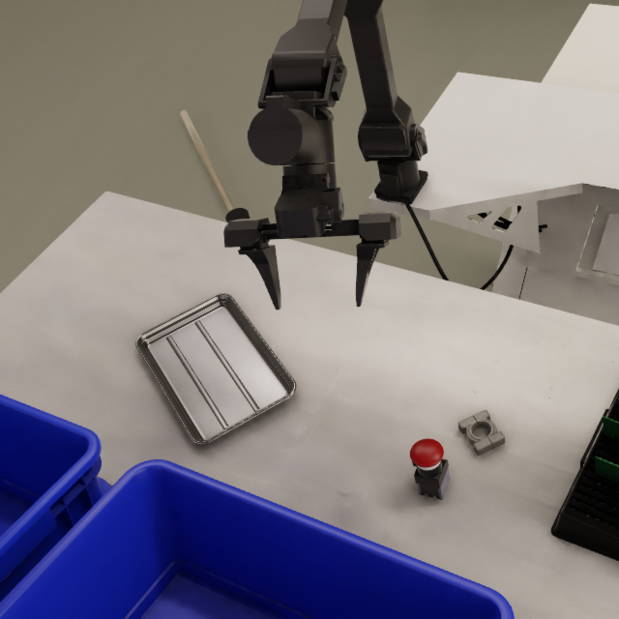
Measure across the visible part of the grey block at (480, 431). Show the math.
Physical size ≈ 4.8 cm
Edges: (471, 416), (492, 448)
Apparent size = sqrt((492 - 471)^2 + (448 - 416)^2) = 38 px
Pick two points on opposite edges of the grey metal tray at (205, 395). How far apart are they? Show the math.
Physical size ≈ 15.0 cm
Edges: (164, 395), (262, 337)
Apparent size = sqrt((262 - 164)^2 + (395 - 337)^2) = 114 px
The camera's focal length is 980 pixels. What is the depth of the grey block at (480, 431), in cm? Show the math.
Depth = focal length * physical size / apparent size = 980 * 4.8 / 38 = 123.8 cm
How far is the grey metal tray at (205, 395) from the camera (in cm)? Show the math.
Depth = focal length * physical size / apparent size = 980 * 15.0 / 114 = 128.9 cm
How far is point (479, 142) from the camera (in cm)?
155.3
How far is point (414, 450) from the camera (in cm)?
108.3
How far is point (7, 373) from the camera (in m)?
1.382
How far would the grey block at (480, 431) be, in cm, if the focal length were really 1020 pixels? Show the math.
Depth = focal length * physical size / apparent size = 1020 * 4.8 / 38 = 128.8 cm
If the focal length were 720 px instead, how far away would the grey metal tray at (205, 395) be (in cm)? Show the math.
Depth = focal length * physical size / apparent size = 720 * 15.0 / 114 = 94.7 cm
